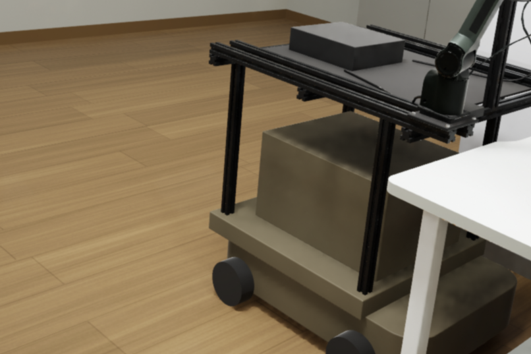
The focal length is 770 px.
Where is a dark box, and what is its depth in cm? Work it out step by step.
Pixel: (330, 44)
Edge pixels: (290, 29), (401, 62)
Apparent span = √((401 − 290)² + (62 − 29)²) = 116 px
True span ≈ 34.5 cm
Depth = focal length × true span / apparent span = 770 × 34.5 / 116 = 229.0 cm
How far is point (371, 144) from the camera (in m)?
2.341
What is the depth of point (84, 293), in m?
2.355
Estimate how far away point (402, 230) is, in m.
2.138
